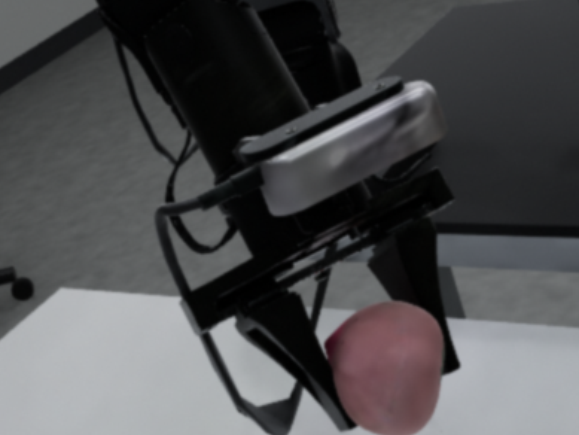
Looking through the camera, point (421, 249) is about 552 millimeters away.
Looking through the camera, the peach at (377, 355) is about 517 millimeters away.
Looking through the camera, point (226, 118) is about 549 millimeters away.
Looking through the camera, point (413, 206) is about 578 millimeters away.
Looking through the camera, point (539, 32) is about 1218 millimeters away.
